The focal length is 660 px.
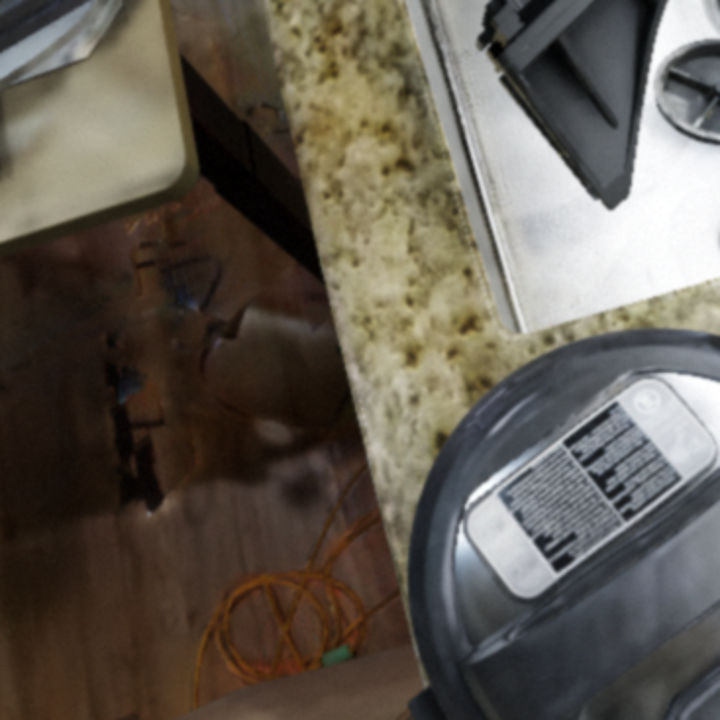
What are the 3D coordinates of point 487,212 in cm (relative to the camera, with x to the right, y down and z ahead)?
(10.6, -11.7, 53.0)

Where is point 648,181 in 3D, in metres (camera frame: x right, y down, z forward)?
(0.226, -0.139, 0.495)

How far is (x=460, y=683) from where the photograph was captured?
0.27 metres

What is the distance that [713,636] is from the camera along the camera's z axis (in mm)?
235

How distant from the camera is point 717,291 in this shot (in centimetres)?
31.4

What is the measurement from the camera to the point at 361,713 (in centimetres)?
58.6

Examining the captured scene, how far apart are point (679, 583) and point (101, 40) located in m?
0.58

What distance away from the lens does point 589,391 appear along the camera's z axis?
0.916ft

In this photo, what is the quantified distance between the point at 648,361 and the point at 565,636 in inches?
4.95

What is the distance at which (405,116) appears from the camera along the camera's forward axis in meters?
0.40

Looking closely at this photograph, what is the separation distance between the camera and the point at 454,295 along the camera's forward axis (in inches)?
14.34

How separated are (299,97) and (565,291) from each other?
23.1 cm

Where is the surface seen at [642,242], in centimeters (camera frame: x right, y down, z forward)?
(21.8, -9.0, 48.5)

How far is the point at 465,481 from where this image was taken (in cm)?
28.8

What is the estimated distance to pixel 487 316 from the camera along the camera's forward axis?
1.163ft
